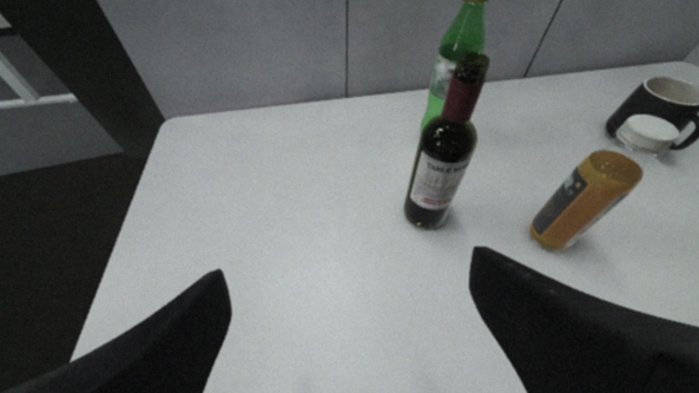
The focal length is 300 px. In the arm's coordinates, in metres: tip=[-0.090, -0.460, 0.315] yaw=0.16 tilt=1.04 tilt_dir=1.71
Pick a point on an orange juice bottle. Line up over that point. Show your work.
Orange juice bottle: pixel (582, 203)
Spot straight below the gripper: (347, 376)
Error right in the picture ≈ 0.275 m
Error up in the picture ≈ 0.133 m
Picture right, in the arm's axes = (cos(yaw), sin(yaw)) = (cos(0.16), sin(0.16)) = (0.987, 0.159)
Picture up, in the arm's axes = (-sin(yaw), cos(yaw)) = (-0.159, 0.987)
Move = error right * picture right + error up * picture up = 0.275 * (0.987, 0.159) + 0.133 * (-0.159, 0.987) = (0.250, 0.175) m
Target = tip + move = (-0.090, -0.460) + (0.250, 0.175) = (0.160, -0.285) m
Distance to move = sqrt(0.250^2 + 0.175^2) = 0.305 m
Already lined up (within 0.02 m)? 0.305 >= 0.02, so no
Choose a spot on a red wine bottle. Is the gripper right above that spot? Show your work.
Red wine bottle: pixel (450, 158)
Spot straight below the gripper: (347, 376)
Error right in the picture ≈ 0.127 m
Error up in the picture ≈ 0.171 m
Picture right, in the arm's axes = (cos(yaw), sin(yaw)) = (cos(0.16), sin(0.16)) = (0.987, 0.159)
Picture up, in the arm's axes = (-sin(yaw), cos(yaw)) = (-0.159, 0.987)
Move = error right * picture right + error up * picture up = 0.127 * (0.987, 0.159) + 0.171 * (-0.159, 0.987) = (0.098, 0.189) m
Target = tip + move = (-0.090, -0.460) + (0.098, 0.189) = (0.008, -0.271) m
Distance to move = sqrt(0.098^2 + 0.189^2) = 0.213 m
Lined up (within 0.02 m)? 0.213 >= 0.02, so no
